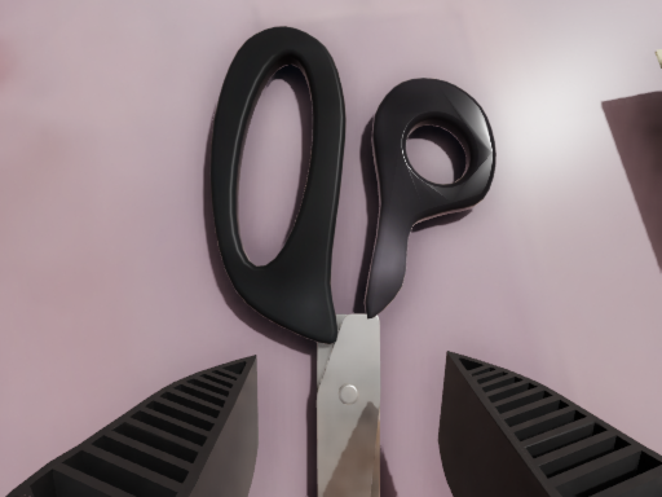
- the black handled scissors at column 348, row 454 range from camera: 109mm
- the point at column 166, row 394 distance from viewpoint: 75mm
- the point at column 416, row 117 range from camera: 125mm
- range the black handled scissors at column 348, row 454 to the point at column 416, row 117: 101mm
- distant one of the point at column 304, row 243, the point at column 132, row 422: the point at column 304, row 243
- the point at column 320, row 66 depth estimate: 128mm
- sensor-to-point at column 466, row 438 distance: 77mm
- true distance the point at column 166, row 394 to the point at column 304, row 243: 56mm
